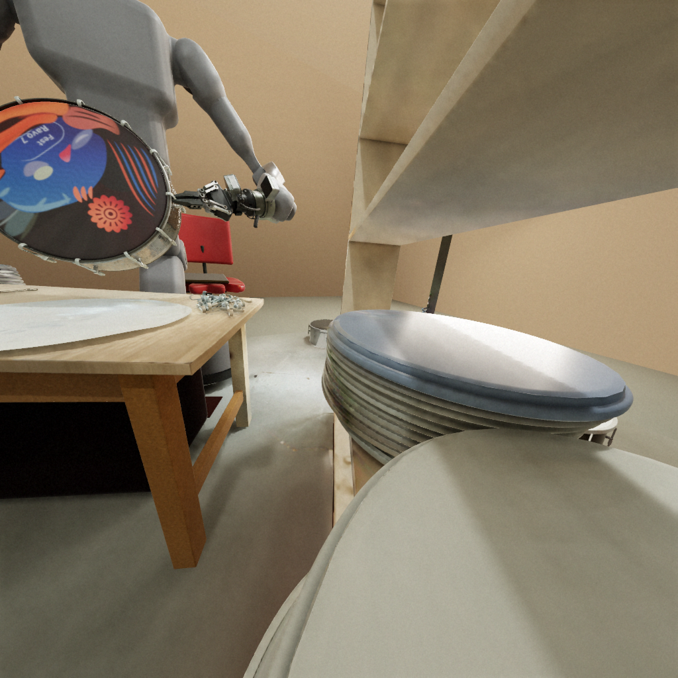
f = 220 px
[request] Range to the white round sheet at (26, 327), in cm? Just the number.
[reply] 33.8
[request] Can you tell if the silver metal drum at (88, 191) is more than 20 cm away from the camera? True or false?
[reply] true
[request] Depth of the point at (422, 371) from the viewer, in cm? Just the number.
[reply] 17.6
